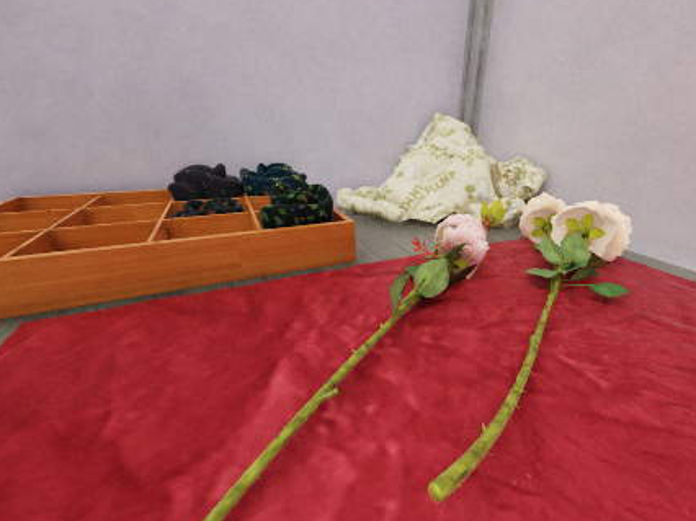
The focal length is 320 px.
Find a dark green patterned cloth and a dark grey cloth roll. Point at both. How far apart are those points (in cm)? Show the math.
Dark green patterned cloth: at (298, 209), depth ≈ 30.2 cm
Dark grey cloth roll: at (188, 182), depth ≈ 40.9 cm
Offset across the image ≈ 17.5 cm
Depth offset = 40.9 − 30.2 = 10.7 cm
Straight-line distance = √(offset across the image² + depth offset²) = √(17.5² + 10.7²) = 20.5 cm
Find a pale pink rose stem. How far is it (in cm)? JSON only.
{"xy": [459, 236], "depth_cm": 28.4}
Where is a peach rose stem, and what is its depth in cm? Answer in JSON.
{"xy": [541, 219], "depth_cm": 37.7}
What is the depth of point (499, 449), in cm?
14.2
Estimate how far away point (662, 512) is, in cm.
11.9
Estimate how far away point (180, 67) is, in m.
0.433
